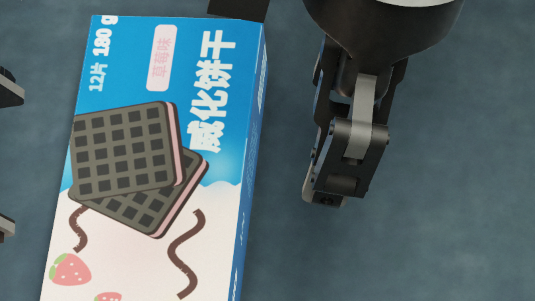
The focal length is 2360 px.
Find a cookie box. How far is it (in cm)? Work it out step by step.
Position in the image: (130, 255)
Edges: (59, 191), (250, 214)
Size in pixels = sqrt((250 - 59)^2 + (214 - 191)^2) = 192 px
Actual size ≈ 10.0 cm
Depth = focal length * actual size / size in pixels = 2360 * 10.0 / 192 = 122.9 cm
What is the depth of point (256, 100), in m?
1.26
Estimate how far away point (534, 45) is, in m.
1.31
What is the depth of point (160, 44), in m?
1.27
